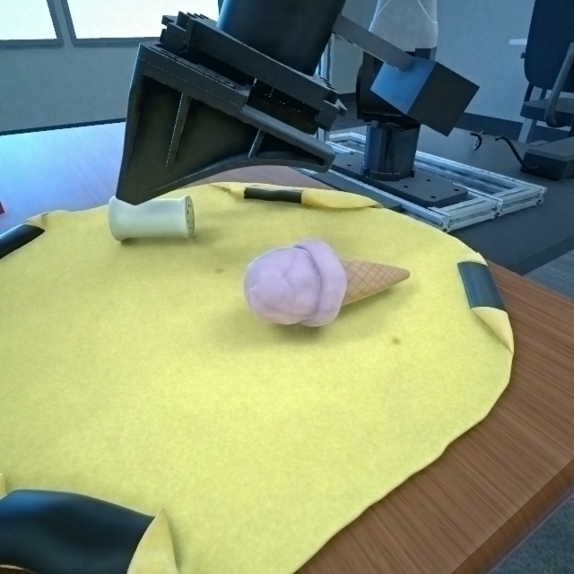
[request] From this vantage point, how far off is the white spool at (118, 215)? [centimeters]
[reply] 25.5 cm
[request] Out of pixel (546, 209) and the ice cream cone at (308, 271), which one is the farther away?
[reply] pixel (546, 209)
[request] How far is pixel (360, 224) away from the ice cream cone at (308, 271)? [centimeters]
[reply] 13.6 cm
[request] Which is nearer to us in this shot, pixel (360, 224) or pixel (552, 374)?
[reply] pixel (552, 374)
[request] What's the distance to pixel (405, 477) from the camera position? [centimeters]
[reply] 13.0 cm
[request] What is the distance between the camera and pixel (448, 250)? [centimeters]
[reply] 26.0 cm
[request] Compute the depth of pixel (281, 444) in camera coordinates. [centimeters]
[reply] 14.1 cm
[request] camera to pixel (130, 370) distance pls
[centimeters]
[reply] 17.1 cm
